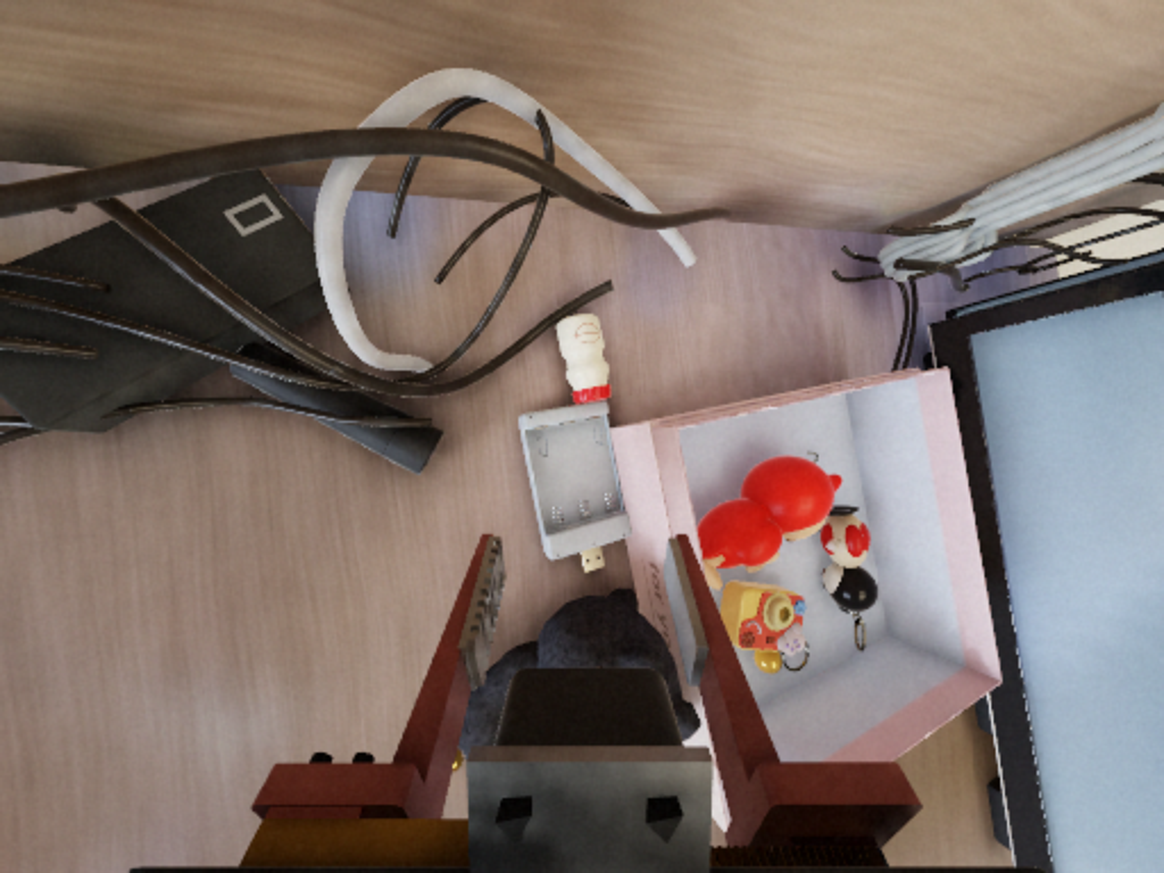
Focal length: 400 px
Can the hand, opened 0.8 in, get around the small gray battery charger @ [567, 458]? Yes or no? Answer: no
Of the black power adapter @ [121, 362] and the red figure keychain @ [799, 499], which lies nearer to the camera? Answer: the black power adapter
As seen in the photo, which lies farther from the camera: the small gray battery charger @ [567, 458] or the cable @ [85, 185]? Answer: the small gray battery charger
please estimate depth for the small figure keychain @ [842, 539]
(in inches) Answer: 10.2 in
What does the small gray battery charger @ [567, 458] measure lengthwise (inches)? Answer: 3.5 in
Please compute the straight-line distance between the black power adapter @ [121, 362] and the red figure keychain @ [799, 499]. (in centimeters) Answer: 29.0 cm
